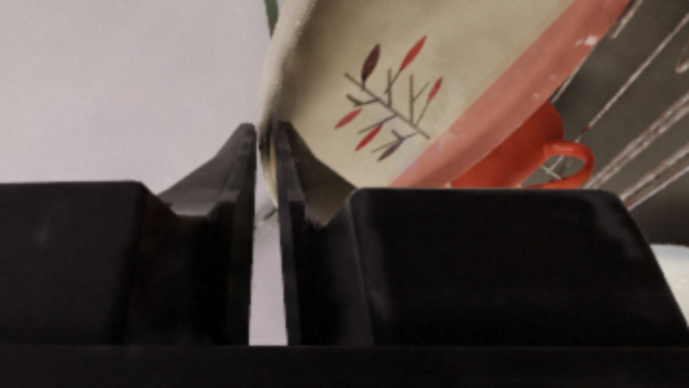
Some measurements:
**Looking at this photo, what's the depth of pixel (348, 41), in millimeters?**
About 139 millimeters

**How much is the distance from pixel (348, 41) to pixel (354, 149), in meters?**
About 0.061 meters

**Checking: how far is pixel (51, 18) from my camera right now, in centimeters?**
About 26.9 centimeters

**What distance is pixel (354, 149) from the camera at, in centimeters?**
About 19.4 centimeters

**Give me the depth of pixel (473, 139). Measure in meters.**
About 0.278 meters

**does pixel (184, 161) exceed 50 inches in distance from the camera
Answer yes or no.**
No

